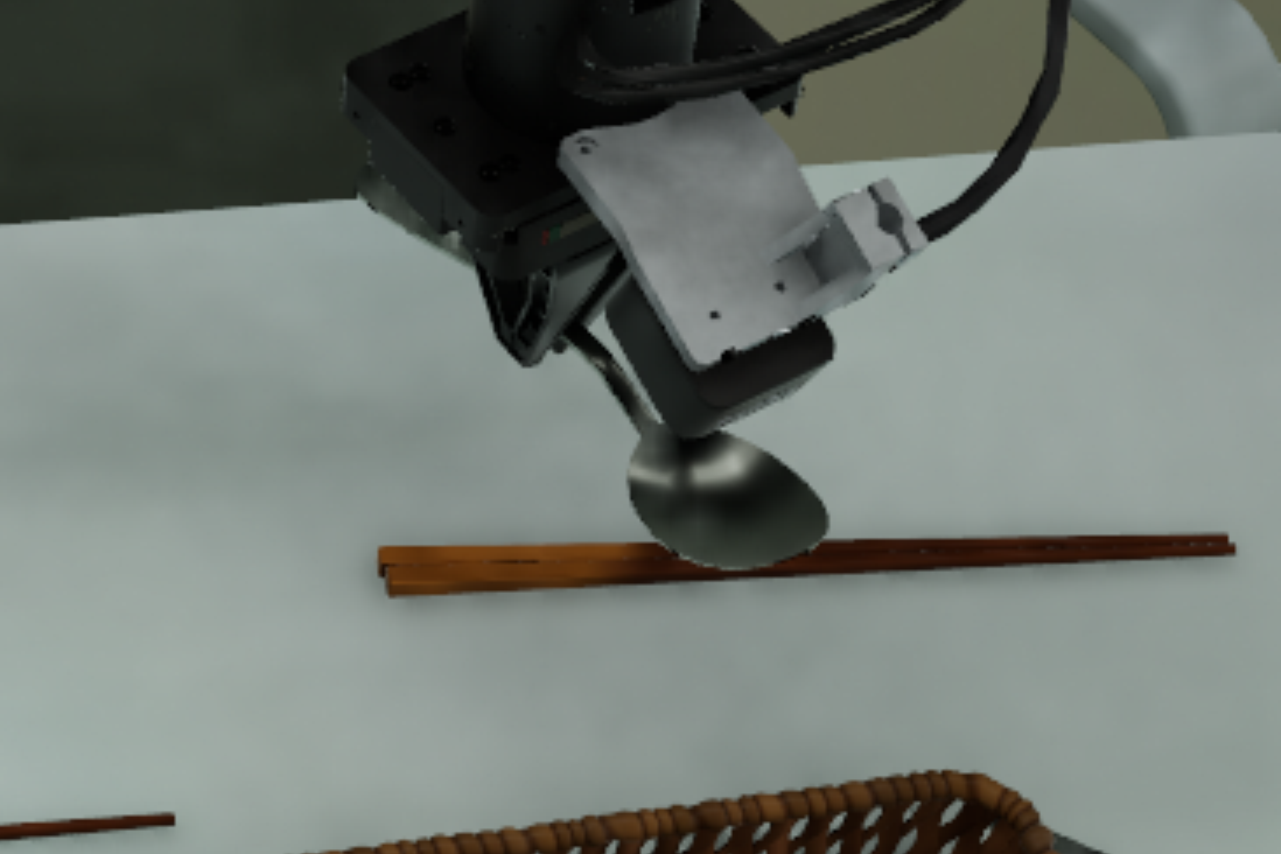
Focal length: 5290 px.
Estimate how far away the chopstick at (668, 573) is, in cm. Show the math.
Physical size ~ 20.7 cm
Opposite edges: (385, 581), (1105, 562)
Apparent size = sqrt((1105 - 385)**2 + (581 - 562)**2) = 720 px
Distance from the camera = focal length * physical size / apparent size = 5290 * 20.7 / 720 = 152.1 cm
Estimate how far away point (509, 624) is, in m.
1.474
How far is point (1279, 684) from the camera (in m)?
1.471
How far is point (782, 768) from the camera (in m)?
1.441
